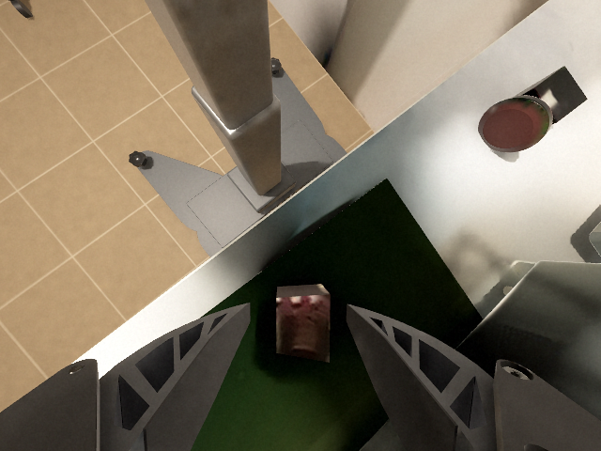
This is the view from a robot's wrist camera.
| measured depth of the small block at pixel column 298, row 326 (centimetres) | 10.7 |
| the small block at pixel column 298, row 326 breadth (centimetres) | 2.9 |
